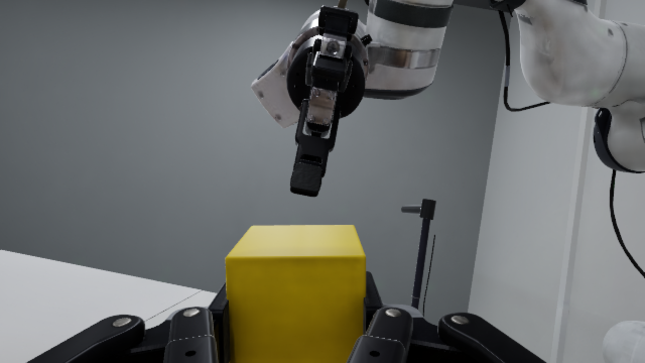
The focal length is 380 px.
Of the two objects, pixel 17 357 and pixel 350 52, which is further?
pixel 17 357

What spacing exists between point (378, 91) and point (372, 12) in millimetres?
91

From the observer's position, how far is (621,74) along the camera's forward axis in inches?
18.08

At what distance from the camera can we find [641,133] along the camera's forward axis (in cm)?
50.9

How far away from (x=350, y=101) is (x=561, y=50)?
0.931 ft

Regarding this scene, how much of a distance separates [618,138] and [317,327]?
0.60 metres

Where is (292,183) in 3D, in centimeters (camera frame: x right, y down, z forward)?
(-2.3, 0.1, 28.9)

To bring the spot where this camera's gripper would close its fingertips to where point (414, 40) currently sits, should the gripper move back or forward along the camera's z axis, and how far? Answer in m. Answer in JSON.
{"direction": "forward", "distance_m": 0.267}

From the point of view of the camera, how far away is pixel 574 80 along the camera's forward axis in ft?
1.53

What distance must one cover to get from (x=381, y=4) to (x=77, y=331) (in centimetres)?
90.0

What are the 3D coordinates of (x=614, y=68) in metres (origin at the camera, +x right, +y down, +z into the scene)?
(0.349, -0.136, 0.456)

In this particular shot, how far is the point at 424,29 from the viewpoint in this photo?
0.43 meters

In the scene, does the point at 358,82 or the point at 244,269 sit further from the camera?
the point at 358,82

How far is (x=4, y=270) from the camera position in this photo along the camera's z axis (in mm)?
1184

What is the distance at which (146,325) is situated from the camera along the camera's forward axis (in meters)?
0.96

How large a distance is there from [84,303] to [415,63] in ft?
3.48

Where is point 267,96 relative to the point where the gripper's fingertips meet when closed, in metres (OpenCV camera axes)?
(-0.052, -0.143, 0.261)

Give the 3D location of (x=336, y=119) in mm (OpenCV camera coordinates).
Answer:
(12, -54, 335)

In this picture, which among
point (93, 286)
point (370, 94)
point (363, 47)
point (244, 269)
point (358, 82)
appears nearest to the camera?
point (244, 269)

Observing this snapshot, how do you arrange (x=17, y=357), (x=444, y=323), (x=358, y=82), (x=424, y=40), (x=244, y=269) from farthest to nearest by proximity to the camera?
(x=17, y=357) → (x=424, y=40) → (x=358, y=82) → (x=244, y=269) → (x=444, y=323)

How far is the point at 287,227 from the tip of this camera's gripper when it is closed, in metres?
0.03

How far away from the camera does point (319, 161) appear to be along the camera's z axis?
1.183 feet

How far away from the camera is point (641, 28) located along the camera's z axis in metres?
0.47

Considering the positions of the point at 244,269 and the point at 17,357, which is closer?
the point at 244,269

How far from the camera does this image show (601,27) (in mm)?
450

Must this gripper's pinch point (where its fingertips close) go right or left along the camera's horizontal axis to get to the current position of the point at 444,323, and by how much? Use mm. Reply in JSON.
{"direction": "right", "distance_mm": 44}

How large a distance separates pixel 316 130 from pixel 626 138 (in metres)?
0.48
